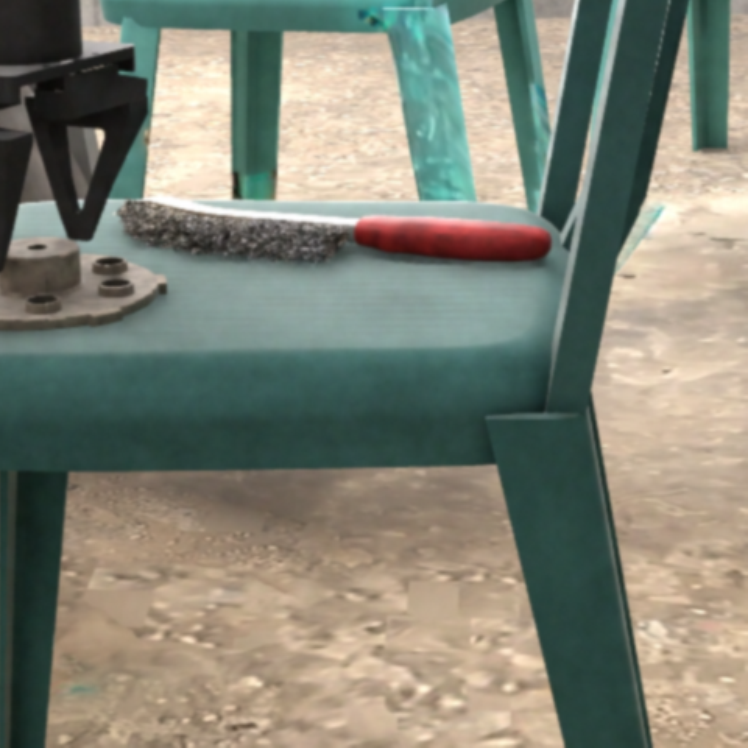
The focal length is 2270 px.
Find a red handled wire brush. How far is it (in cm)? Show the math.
Pixel: (217, 228)
Opposite edges: (118, 221), (546, 254)
Size in the image = √((546 - 118)² + (254 - 221)²) = 429 px
Physical size ≈ 24.1 cm
Distance = focal length × physical size / size in the image = 2270 × 24.1 / 429 = 127.5 cm
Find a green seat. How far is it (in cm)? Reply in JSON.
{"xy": [387, 399], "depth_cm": 103.1}
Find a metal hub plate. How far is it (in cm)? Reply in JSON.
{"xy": [49, 270], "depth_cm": 113.1}
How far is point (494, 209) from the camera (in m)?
1.29
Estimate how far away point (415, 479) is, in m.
2.03
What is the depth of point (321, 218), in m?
1.23
